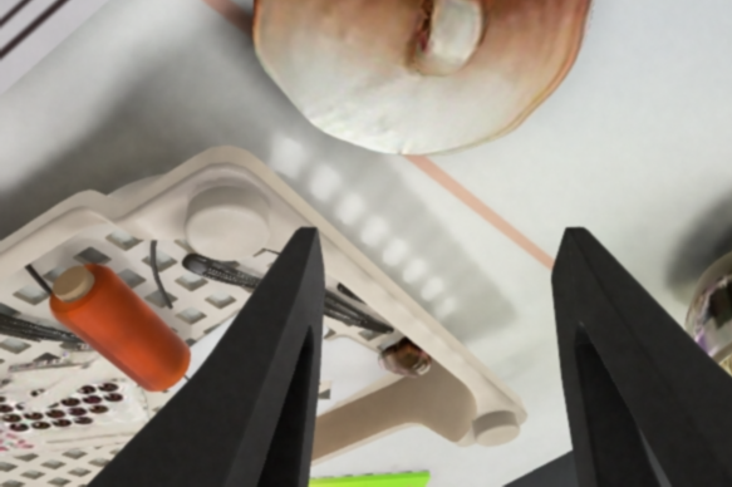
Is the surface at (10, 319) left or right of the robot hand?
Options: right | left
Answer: left
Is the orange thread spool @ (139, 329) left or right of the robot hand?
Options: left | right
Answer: left
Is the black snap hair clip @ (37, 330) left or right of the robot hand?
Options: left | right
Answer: left
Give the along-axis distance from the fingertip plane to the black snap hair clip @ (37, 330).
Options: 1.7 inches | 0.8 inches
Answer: 1.7 inches
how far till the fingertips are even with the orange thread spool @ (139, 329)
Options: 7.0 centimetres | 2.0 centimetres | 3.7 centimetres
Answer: 3.7 centimetres
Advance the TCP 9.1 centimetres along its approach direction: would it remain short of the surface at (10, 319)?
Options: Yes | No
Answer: No
